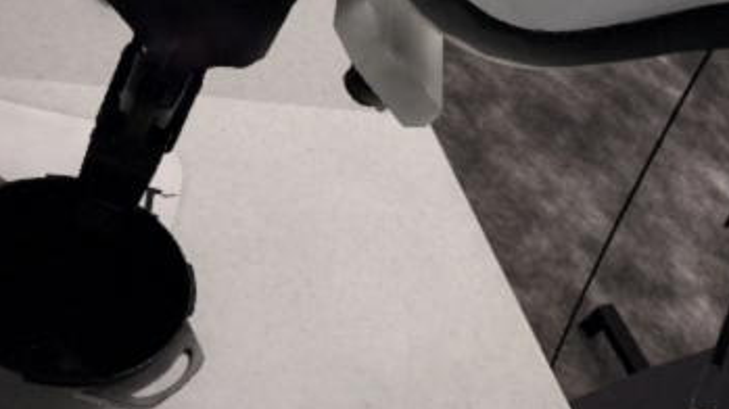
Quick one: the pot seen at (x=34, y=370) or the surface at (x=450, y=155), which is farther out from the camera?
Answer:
surface at (x=450, y=155)
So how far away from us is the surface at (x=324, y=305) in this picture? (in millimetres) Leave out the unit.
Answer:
556
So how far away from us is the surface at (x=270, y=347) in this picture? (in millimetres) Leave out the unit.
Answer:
516
